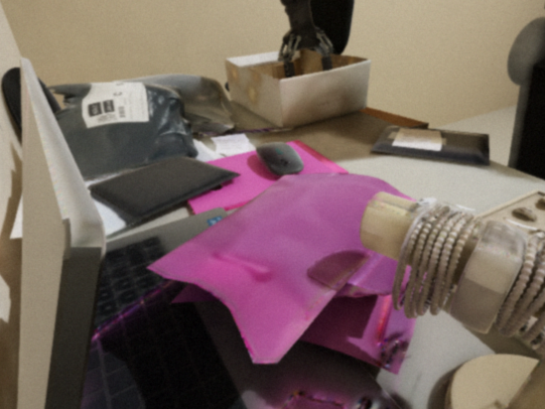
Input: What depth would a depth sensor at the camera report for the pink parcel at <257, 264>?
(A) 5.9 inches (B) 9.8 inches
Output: B
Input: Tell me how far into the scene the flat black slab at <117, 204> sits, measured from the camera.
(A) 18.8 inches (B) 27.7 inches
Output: A
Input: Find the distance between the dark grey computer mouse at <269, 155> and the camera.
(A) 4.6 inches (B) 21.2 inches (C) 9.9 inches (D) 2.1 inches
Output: B
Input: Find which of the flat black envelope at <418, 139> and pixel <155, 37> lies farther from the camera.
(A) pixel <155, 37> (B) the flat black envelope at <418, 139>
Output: A
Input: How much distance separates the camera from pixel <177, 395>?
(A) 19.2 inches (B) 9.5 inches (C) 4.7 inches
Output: B
